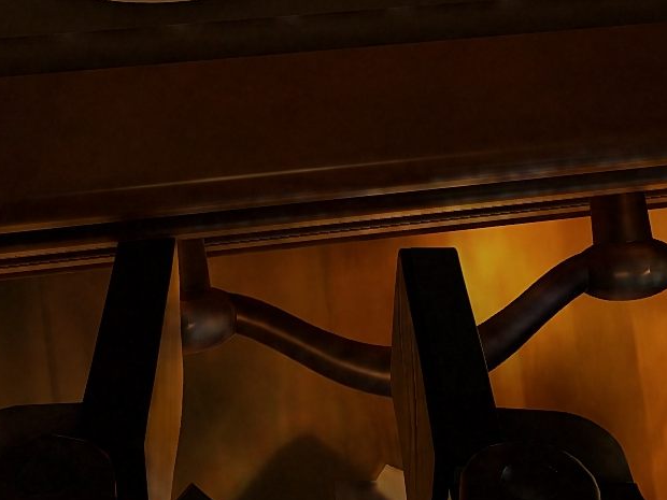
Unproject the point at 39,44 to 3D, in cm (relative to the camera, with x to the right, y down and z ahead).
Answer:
(-3.5, -2.4, 14.6)

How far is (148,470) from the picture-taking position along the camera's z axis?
12.1cm

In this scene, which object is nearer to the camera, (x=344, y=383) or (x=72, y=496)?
(x=72, y=496)

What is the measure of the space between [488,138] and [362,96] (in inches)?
0.55

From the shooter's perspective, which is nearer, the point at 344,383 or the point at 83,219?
the point at 83,219

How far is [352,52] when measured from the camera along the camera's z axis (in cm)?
12.6

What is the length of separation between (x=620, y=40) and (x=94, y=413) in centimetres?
6.6

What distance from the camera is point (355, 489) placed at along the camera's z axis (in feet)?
3.29

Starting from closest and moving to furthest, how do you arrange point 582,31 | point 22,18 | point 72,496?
1. point 72,496
2. point 582,31
3. point 22,18

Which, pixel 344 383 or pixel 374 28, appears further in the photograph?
pixel 344 383

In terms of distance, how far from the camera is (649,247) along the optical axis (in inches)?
8.21

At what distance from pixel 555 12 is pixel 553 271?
62 millimetres

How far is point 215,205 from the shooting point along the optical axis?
12.6 cm

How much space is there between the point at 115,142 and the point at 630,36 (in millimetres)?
55

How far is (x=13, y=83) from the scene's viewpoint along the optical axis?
120 millimetres

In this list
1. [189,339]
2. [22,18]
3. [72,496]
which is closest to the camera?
[72,496]

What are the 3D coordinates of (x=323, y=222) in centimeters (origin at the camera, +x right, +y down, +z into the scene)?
(-0.1, -0.4, 17.5)

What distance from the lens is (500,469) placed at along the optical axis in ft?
0.36

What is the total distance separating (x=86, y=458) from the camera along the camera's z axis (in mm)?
111

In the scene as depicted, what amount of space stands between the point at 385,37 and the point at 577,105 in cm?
3.3

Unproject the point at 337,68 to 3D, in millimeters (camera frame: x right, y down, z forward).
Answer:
(0, -18, 126)

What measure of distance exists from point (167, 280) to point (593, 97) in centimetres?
5.0

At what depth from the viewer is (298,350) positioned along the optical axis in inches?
7.90
